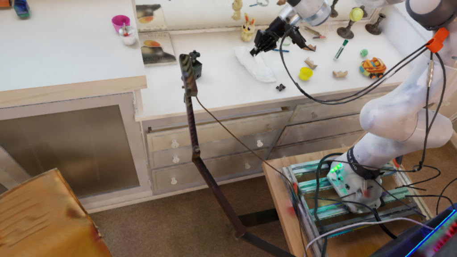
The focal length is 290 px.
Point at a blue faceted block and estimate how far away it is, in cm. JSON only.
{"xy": [24, 10], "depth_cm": 94.3}
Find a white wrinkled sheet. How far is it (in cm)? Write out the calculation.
Pixel: (243, 54)
Endpoints: (241, 46), (268, 82)
Apparent span = √((268 - 241)² + (82 - 46)²) = 45 px
True span ≈ 19.1 cm
Distance = focal length · true span / apparent span = 290 · 19.1 / 45 = 123.1 cm
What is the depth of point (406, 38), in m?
1.502
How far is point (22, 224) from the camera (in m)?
1.014
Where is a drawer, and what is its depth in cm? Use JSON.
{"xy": [290, 132], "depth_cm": 155.0}
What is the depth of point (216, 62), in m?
1.297
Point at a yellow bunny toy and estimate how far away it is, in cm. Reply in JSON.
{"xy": [247, 28], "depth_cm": 133.2}
